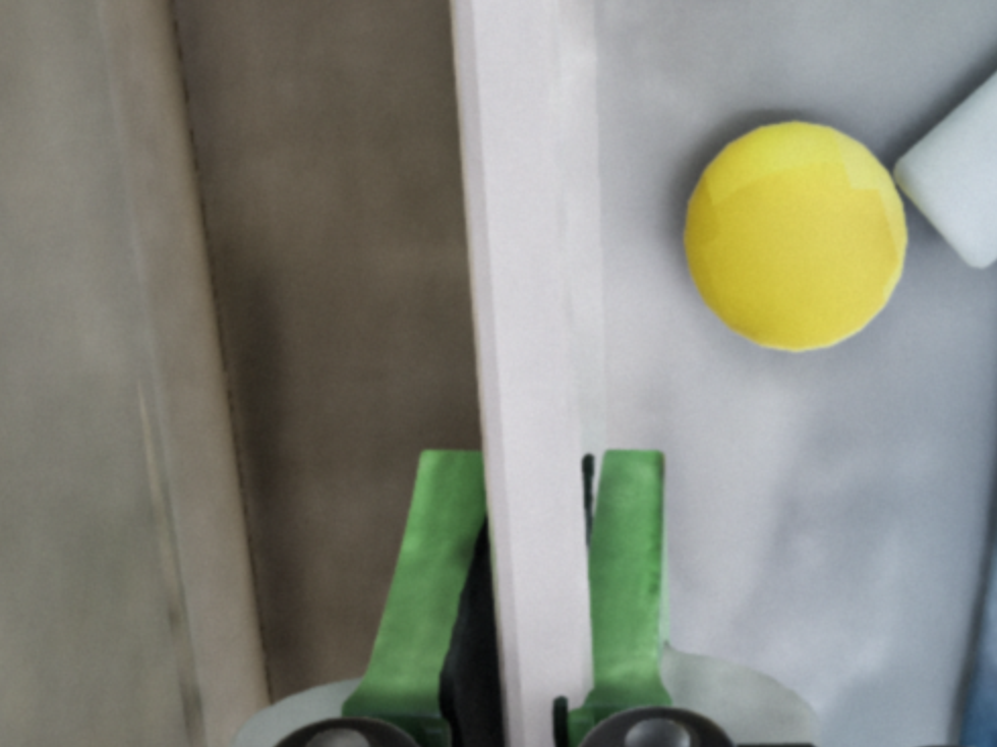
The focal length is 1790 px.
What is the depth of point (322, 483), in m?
0.280
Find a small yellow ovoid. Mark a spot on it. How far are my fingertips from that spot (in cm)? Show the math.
Where the fingertips would meet: pixel (553, 575), depth: about 17.0 cm
Small yellow ovoid: pixel (792, 251), depth: about 18.2 cm
Ahead = object depth - fingertip depth = 18.2 - 17.0 = 1.2 cm
Right of the fingertips: about 2.3 cm
Down from the fingertips: about -3.2 cm
Total distance = sqrt(ahead^2 + right^2 + down^2) = sqrt(1.2^2 + 2.3^2 + (-3.2)^2) = 4.1 cm
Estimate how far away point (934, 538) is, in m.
0.224
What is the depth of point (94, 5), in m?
0.155
